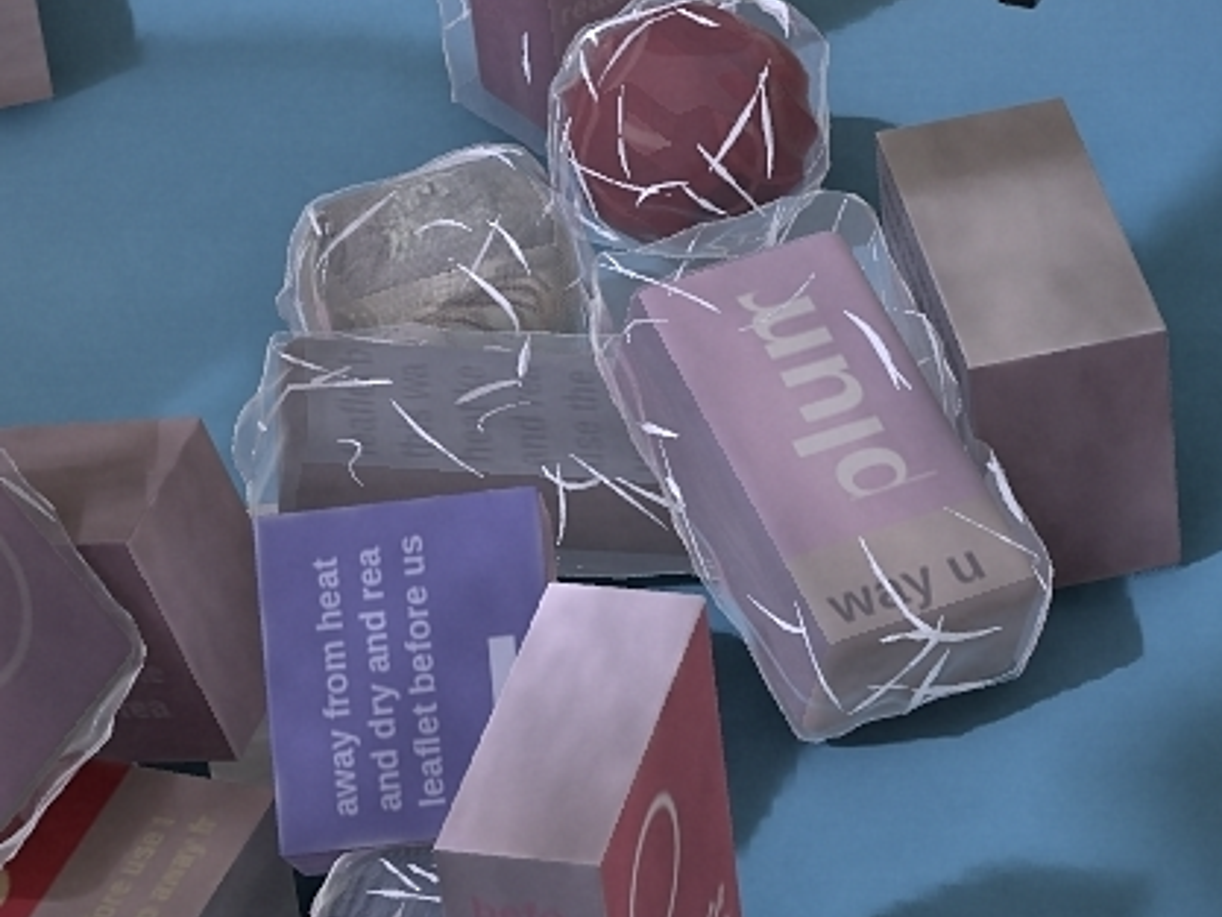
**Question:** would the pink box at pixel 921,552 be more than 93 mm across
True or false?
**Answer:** False.

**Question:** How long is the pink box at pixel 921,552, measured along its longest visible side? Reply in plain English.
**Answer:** Approximately 72 mm.

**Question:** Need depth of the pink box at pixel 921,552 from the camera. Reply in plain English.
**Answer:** That's 751 mm.

